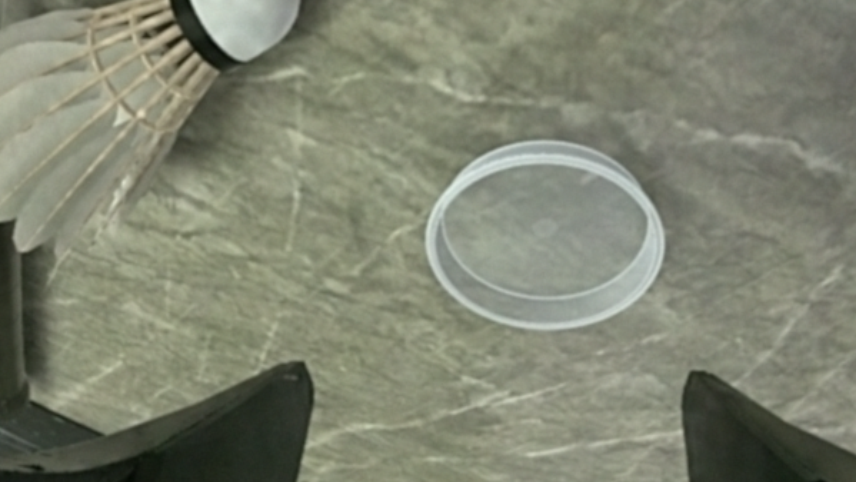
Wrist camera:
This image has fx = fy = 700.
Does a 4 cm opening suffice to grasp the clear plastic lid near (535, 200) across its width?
No

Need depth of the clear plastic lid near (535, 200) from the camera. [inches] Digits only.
8

